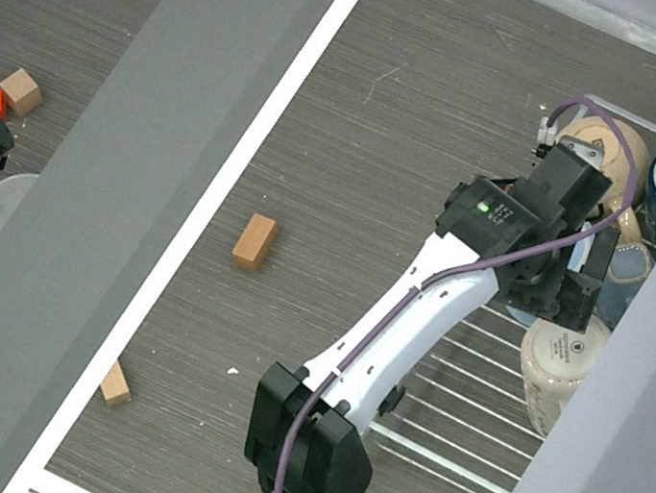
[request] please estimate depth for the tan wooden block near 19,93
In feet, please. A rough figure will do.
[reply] approx. 12 feet
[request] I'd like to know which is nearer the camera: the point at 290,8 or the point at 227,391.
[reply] the point at 290,8
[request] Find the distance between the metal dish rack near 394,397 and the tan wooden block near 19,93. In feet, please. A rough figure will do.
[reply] approx. 2 feet
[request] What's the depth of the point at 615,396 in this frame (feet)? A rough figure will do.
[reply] approx. 8 feet
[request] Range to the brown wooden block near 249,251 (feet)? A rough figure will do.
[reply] approx. 12 feet
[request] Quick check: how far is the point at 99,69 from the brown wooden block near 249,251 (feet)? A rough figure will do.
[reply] approx. 1 foot
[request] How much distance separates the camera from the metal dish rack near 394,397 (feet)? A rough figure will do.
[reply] approx. 11 feet
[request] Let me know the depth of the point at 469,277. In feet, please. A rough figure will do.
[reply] approx. 10 feet
